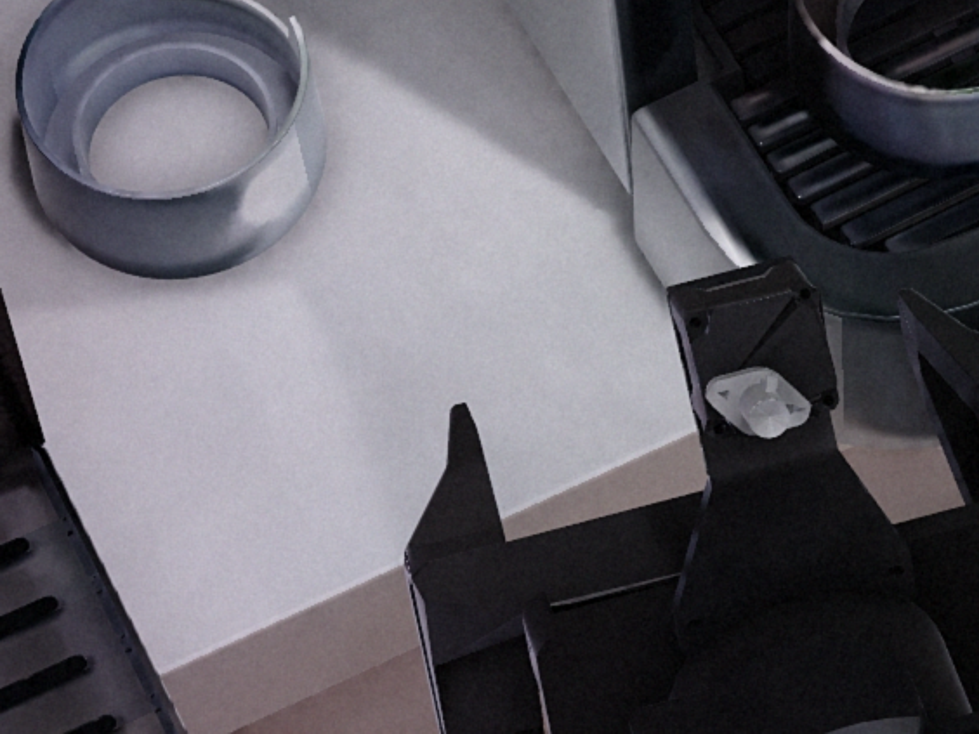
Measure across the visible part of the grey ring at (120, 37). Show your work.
True span ~ 7.5 cm
Opposite edges: (17, 102), (326, 158)
Span in pixels = sqrt((326 - 17)**2 + (158 - 102)**2) = 314 px
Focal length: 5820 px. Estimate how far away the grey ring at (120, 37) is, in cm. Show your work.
Distance = focal length * true span / span in pixels = 5820 * 7.5 / 314 = 139.0 cm
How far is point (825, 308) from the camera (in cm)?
132.8
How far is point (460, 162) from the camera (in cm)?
142.0
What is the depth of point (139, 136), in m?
1.426
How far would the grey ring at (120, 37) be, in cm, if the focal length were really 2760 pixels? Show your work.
Distance = focal length * true span / span in pixels = 2760 * 7.5 / 314 = 65.9 cm
